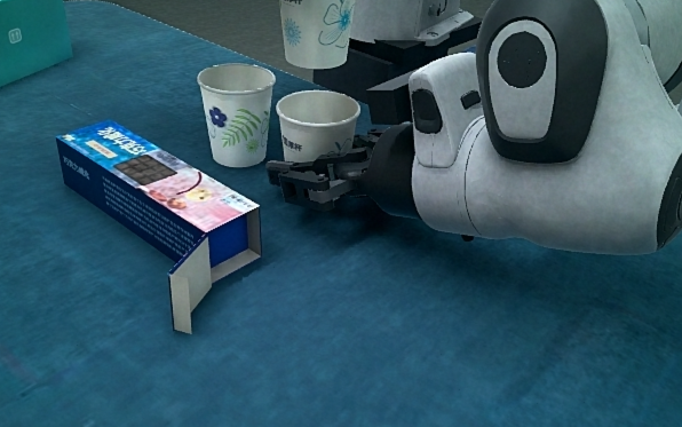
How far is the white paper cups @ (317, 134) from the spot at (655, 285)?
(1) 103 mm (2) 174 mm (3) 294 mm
(3) 294 mm
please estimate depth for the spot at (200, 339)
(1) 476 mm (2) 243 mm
(1) 476 mm
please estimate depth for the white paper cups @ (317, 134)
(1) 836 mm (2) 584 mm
(2) 584 mm
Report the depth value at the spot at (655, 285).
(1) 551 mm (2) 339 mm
(1) 551 mm
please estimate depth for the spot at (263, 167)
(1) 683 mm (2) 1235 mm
(1) 683 mm
